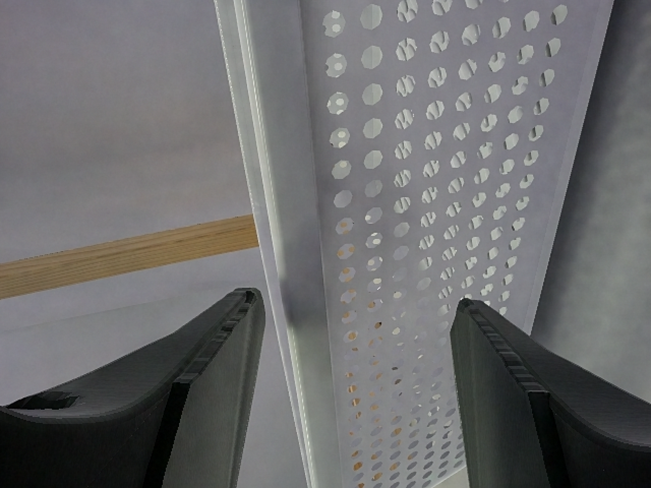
| greater camera distance (the spot at (311,345), the spot at (435,270)) | spot at (435,270) |
| the spot at (471,169) to the spot at (187,391) dist (cm) | 9.9 |
| how much farther the spot at (471,169) is than the spot at (187,391) (cm) | 7.4 |
| the spot at (588,478) camera depth (cm) | 7.5 |
| the spot at (337,283) depth (cm) | 16.6 |
